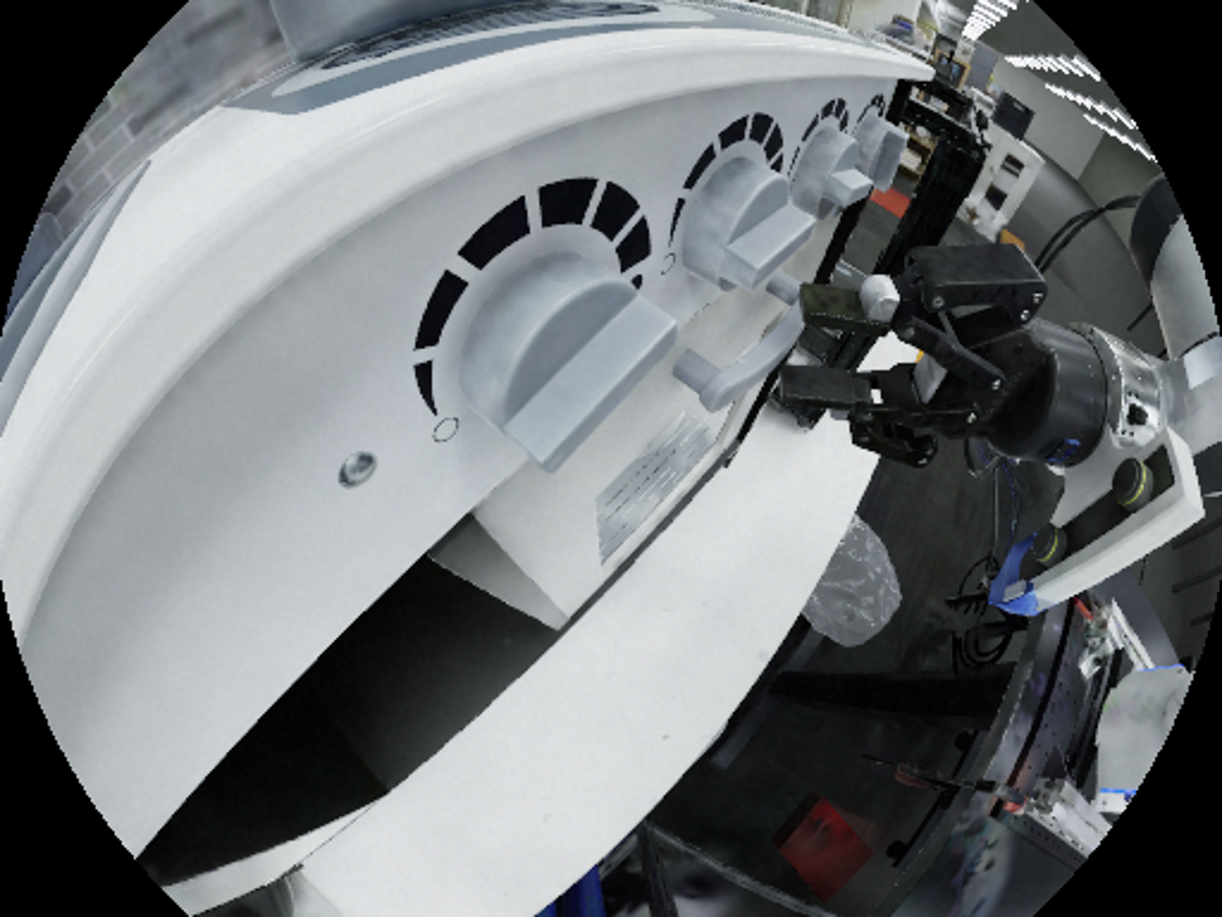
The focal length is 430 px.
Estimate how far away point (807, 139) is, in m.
0.113
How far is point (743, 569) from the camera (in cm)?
52.0
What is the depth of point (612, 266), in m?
0.089
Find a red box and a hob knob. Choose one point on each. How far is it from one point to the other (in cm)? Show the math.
Red box: pixel (829, 868), depth ≈ 79.0 cm
Hob knob: pixel (581, 325), depth ≈ 7.3 cm
Difference across the image ≈ 150.6 cm
Depth difference = 79.0 - 7.3 = 71.7 cm
Distance = sqrt(difference across the image^2 + depth difference^2) = sqrt(150.6^2 + 71.7^2) = 166.8 cm
